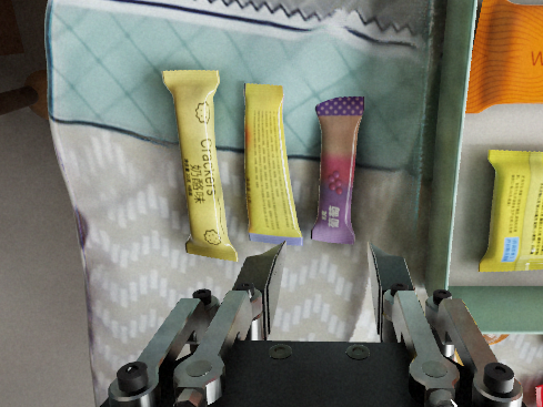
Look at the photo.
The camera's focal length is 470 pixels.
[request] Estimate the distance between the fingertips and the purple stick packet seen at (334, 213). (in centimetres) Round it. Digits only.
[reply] 8
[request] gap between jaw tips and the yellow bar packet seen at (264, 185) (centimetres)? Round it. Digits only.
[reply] 9
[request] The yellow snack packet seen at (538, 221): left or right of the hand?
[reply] right
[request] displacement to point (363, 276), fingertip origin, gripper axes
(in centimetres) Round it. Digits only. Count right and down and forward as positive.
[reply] +2, +7, +10
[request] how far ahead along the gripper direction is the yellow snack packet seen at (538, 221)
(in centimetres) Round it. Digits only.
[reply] 8
